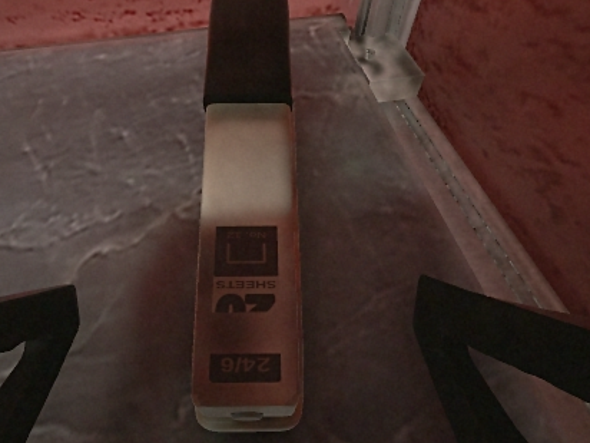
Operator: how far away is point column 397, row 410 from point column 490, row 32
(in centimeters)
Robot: 18.6 cm
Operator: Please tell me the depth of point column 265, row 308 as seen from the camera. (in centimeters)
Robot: 8.8 cm
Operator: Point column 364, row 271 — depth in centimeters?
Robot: 13.5 cm
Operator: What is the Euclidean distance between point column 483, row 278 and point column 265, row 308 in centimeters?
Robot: 13.9 cm
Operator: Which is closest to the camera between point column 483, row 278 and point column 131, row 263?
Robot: point column 131, row 263
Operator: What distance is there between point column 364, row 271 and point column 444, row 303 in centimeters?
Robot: 4.4 cm
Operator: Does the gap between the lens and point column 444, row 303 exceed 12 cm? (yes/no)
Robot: no
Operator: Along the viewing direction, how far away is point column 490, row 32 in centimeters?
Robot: 19.4 cm
